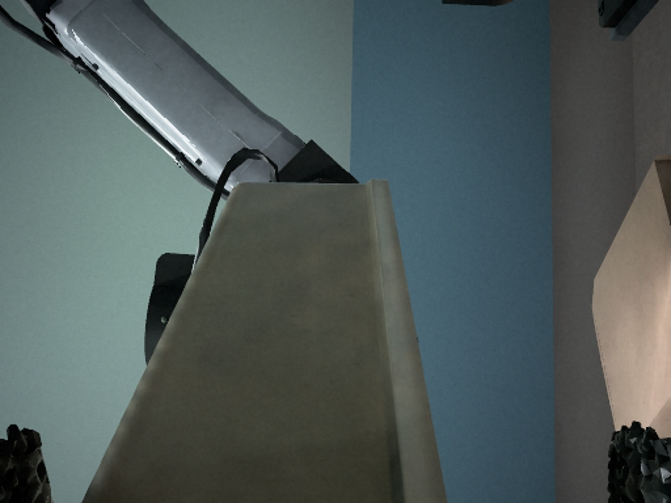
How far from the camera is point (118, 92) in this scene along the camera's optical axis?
0.522 metres

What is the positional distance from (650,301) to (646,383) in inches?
4.20

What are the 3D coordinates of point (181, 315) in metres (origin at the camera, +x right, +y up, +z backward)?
(-0.037, -0.015, -0.195)

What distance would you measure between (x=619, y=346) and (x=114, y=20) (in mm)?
883

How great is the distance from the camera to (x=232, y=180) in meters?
0.490

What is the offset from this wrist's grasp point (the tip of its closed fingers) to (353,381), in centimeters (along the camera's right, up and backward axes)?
(0.4, 1.0, -3.3)

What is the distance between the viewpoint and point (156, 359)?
17.4 cm

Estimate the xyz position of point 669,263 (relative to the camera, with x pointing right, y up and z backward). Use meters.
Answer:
(0.412, -0.015, -0.991)

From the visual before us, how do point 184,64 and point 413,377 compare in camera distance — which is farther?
point 184,64

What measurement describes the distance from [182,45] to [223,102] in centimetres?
4.7

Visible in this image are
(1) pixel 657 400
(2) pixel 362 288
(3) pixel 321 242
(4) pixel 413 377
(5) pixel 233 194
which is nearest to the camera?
(4) pixel 413 377

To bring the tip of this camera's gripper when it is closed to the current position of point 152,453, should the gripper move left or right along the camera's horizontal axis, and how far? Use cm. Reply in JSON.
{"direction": "left", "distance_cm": 3.2}

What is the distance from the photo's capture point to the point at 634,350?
108.7 centimetres

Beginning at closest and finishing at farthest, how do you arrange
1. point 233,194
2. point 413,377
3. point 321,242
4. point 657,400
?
point 413,377 → point 321,242 → point 233,194 → point 657,400

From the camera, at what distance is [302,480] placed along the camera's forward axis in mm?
135

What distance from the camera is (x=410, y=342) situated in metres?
0.179

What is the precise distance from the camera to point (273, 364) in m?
0.172

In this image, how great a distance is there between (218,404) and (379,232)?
103 millimetres

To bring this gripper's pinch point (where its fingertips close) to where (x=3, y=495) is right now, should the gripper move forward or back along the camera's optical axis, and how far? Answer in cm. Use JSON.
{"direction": "back", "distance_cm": 2.0}

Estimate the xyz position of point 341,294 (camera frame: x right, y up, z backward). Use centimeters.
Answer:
(0.2, -1.1, -20.7)

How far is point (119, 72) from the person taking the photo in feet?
1.661

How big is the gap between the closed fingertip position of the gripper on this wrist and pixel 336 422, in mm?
20

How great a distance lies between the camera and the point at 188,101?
0.503 m

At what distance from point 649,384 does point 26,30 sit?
857 millimetres

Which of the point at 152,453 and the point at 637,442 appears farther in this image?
the point at 152,453

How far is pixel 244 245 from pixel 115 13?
327mm
